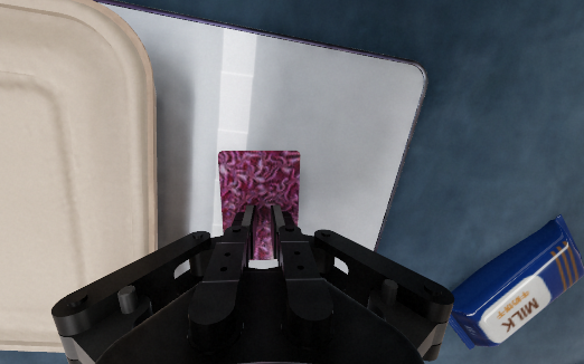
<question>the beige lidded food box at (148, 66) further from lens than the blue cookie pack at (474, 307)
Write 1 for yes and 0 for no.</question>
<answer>0</answer>
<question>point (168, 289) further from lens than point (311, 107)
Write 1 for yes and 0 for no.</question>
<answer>0</answer>
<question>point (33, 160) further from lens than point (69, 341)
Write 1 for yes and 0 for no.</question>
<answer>1</answer>
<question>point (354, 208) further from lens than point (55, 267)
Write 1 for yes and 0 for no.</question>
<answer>1</answer>
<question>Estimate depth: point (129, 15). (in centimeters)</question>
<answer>12.1 centimetres</answer>
